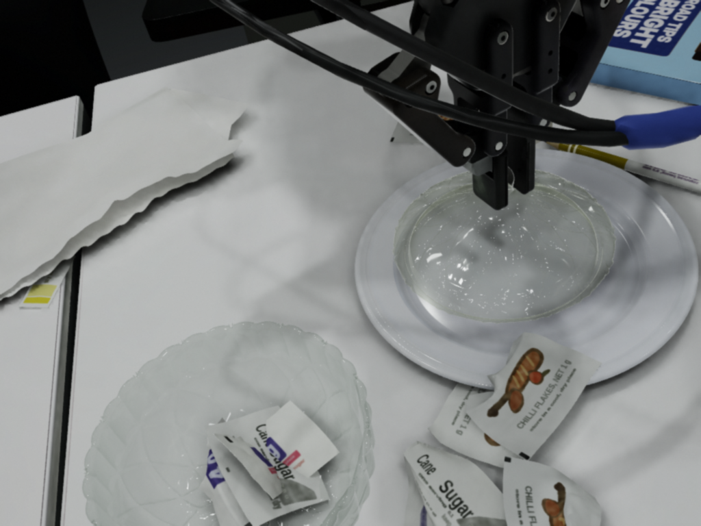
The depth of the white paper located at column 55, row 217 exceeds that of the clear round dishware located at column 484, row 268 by 13.5 centimetres.
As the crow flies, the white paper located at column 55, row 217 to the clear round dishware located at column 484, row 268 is 31.3 centimetres.
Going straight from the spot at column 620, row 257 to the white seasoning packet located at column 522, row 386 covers 11.4 centimetres.
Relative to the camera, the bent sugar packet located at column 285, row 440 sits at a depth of 33.7 centimetres.
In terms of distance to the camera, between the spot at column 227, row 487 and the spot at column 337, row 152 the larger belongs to the spot at column 337, row 152.
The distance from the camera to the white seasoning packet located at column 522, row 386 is 33.7 centimetres.
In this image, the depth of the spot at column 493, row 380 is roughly 34.1 centimetres.
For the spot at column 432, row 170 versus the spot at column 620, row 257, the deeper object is the spot at column 432, row 170.
